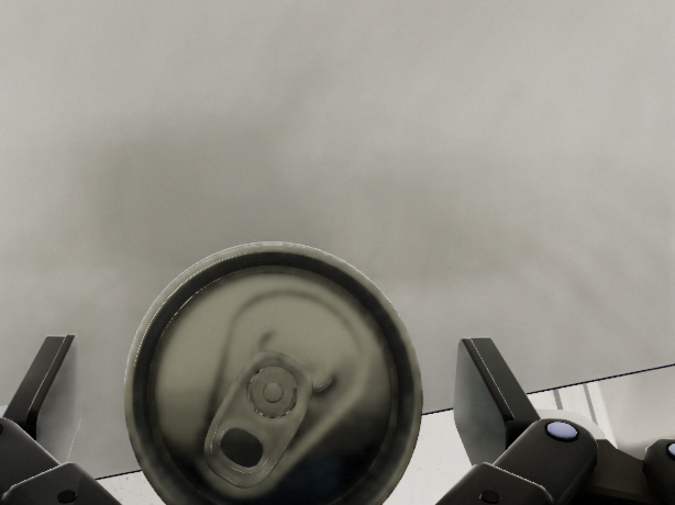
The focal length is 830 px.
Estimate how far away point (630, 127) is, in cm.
26.6
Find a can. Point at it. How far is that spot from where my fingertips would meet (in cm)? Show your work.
Where the fingertips would meet: at (267, 346), depth ~ 20.2 cm
Can: at (327, 362), depth ~ 15.2 cm
Forward = object depth - fingertip depth = 15.2 - 20.2 = -5.0 cm
Right of the fingertips ~ 1.0 cm
Down from the fingertips ~ -0.8 cm
Total distance = sqrt(forward**2 + right**2 + down**2) = sqrt((-5.0)**2 + 1.0**2 + (-0.8)**2) = 5.2 cm
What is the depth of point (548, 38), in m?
0.272
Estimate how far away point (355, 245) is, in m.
0.259
